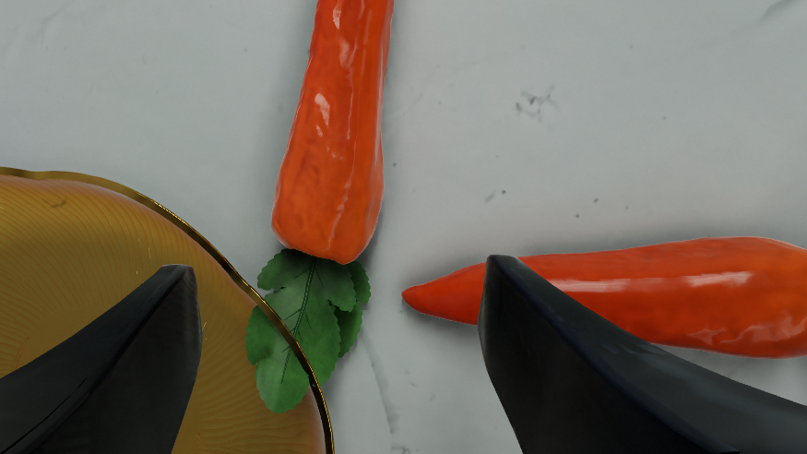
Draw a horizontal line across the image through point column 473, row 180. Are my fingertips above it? No
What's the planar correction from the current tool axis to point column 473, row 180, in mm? Right: 55mm, down: 13mm
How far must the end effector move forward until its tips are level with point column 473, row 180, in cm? 9.1cm
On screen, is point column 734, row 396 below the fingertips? Yes
